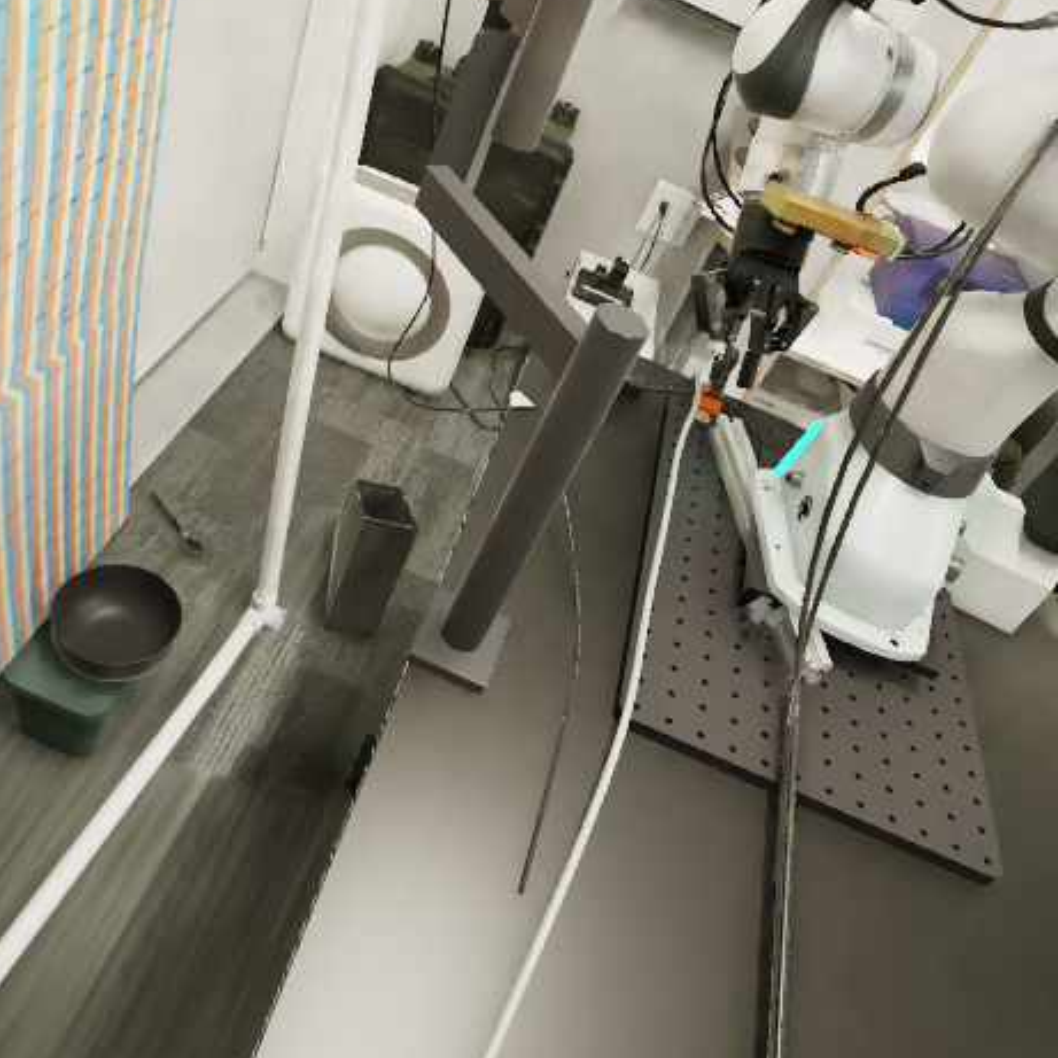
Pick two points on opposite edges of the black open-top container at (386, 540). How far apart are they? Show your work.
Physical span ≈ 29.9 cm
Edge pixels: (343, 633), (392, 485)
Span in the image = √((392 − 343)² + (633 − 485)²) = 156 px
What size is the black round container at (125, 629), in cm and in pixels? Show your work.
Physical span ≈ 18.0 cm
Edge pixels: (51, 623), (180, 623)
Span in the image = 180 − 51 = 129 px
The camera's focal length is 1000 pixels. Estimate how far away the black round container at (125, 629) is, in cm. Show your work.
Depth = focal length × physical span ÷ span in the image = 1000 × 18.0 ÷ 129 = 139.5 cm
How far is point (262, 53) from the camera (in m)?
1.989
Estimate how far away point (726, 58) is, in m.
2.285
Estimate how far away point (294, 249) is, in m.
2.480
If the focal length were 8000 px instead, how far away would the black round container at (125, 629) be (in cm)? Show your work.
Depth = focal length × physical span ÷ span in the image = 8000 × 18.0 ÷ 129 = 1116.3 cm
